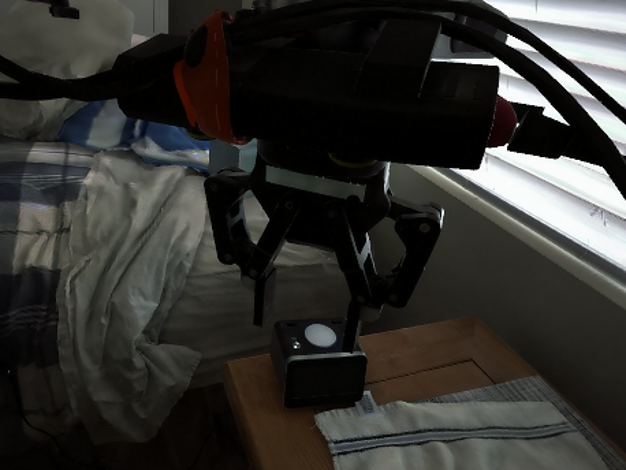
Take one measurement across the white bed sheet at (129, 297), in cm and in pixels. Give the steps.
Real size ≈ 18.9 cm
Opposite edges: (56, 295), (177, 299)
Size in pixels = √((177 − 56)² + (299 − 295)²) = 121 px
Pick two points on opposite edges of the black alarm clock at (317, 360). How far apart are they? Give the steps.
Real size ≈ 11.1 cm
Opposite edges: (273, 365), (366, 356)
Size in pixels = √((366 − 273)² + (365 − 356)²) = 93 px
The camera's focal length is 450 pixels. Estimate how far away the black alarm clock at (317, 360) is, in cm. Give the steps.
Depth = focal length × real size / size in pixels = 450 × 11.1 / 93 = 53.7 cm
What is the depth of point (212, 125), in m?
0.159
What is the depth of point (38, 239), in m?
0.730
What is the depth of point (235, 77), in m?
0.153
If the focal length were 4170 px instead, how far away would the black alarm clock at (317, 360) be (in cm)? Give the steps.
Depth = focal length × real size / size in pixels = 4170 × 11.1 / 93 = 497.7 cm
